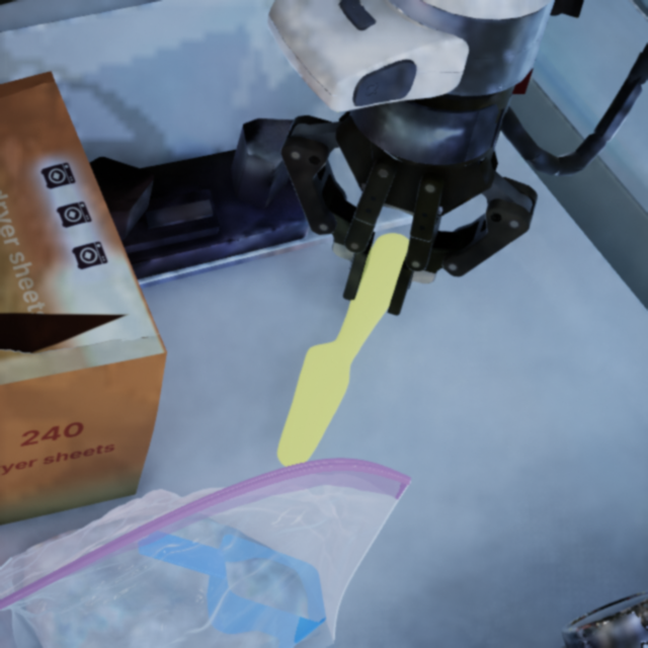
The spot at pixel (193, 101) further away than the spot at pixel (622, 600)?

Yes

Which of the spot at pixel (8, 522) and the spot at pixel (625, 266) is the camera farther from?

The spot at pixel (625, 266)

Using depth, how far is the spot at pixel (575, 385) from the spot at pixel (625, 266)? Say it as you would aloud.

One hundred eighty-one millimetres

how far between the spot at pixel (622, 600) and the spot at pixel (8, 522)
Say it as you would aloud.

Three hundred millimetres

